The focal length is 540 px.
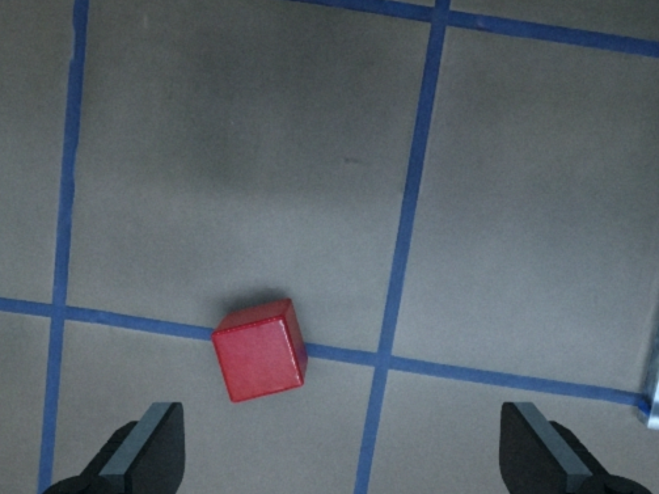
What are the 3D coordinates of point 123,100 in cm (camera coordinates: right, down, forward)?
(-14.1, -10.0, 37.2)

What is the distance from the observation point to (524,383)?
395 millimetres

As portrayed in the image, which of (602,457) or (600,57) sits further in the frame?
(602,457)

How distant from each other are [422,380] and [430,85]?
209mm

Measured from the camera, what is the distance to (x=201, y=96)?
37.1cm

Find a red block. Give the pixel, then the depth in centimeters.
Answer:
(245, 336), 34.3 centimeters

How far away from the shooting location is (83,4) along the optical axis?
0.36m

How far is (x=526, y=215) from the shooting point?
1.239ft

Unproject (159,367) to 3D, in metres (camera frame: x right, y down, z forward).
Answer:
(-0.125, 0.088, 0.400)

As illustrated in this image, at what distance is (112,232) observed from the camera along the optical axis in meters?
0.39

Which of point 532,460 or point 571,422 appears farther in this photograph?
point 571,422

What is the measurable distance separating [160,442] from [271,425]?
0.29m

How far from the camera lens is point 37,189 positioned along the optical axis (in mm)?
383

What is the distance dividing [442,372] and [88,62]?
329 mm

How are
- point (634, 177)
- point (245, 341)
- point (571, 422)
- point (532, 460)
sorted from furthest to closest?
point (571, 422), point (634, 177), point (245, 341), point (532, 460)

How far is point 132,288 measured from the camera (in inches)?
15.43

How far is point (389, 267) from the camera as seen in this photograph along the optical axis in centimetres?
38.5

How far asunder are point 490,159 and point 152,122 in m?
0.23
